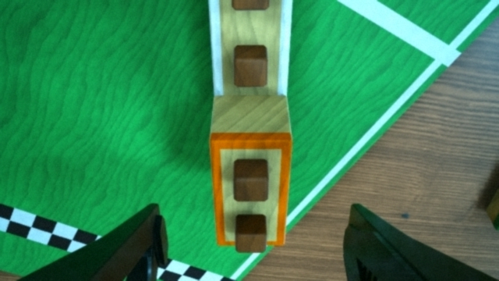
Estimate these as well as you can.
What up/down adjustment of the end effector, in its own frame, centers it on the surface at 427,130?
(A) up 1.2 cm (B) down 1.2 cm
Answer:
B
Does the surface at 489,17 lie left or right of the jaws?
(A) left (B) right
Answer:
B
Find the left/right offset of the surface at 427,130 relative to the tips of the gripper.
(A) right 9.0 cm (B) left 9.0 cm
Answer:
A
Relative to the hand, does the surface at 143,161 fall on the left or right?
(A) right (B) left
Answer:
B
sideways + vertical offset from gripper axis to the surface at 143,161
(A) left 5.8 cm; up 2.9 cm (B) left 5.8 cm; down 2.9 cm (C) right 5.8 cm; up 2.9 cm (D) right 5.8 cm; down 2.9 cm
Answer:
B
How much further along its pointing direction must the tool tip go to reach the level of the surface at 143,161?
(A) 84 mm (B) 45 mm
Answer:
A
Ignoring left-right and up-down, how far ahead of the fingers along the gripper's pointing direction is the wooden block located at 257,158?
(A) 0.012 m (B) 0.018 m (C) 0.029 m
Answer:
C
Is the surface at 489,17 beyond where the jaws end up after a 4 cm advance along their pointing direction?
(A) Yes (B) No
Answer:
A
